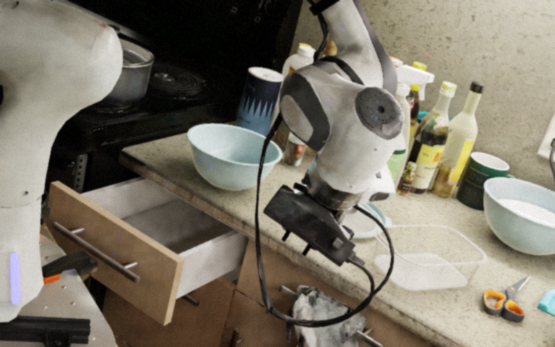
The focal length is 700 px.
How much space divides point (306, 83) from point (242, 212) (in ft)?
1.330

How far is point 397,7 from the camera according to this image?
1651 mm

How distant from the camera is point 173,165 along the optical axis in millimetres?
1374

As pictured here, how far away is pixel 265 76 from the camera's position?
1592 millimetres

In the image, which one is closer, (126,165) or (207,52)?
(126,165)

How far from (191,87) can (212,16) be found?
23.4 cm

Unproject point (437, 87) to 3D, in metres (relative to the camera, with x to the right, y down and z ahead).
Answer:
(0.372, -0.199, 1.636)

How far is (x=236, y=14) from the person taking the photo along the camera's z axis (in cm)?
174.3

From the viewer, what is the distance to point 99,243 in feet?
4.035

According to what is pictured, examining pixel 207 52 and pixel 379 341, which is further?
pixel 207 52

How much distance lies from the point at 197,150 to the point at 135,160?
0.155 m

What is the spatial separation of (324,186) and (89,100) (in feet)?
1.111

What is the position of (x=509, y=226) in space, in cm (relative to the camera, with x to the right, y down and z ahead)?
(44.7, 10.2, 135.4)

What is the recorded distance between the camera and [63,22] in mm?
771

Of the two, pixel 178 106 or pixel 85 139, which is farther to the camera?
pixel 178 106

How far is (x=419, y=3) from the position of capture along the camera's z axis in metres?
1.620

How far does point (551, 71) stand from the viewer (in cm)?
149.0
